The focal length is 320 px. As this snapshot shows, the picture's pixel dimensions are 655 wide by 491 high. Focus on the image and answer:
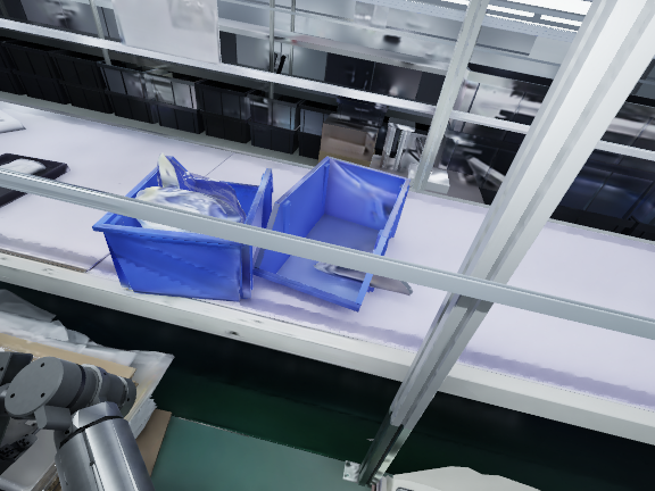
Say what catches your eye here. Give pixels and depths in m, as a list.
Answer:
- white plastic sheet [79,348]: 0.749 m
- brown cardboard sheet [22,342]: 0.745 m

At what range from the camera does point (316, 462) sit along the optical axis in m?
0.802

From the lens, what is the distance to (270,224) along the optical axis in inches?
22.70

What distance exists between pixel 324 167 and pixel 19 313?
2.772 ft

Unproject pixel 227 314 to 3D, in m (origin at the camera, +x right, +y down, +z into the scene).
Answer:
(-0.170, 0.118, 0.562)

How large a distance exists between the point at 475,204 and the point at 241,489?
3.271 feet

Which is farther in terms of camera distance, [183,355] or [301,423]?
[183,355]

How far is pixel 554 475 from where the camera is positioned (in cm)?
83.0

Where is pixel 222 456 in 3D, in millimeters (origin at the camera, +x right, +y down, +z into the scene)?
(-253, 511, 793)

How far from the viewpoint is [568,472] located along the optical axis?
0.840 m

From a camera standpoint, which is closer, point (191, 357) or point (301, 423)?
point (301, 423)

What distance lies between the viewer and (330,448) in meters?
0.832

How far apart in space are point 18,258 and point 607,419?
1045mm

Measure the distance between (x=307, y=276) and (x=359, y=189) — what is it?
0.264m

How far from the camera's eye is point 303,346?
1.803 feet

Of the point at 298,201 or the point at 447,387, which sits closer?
the point at 447,387

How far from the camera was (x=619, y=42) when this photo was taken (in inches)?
8.08

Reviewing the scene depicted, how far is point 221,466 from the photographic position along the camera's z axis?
776mm
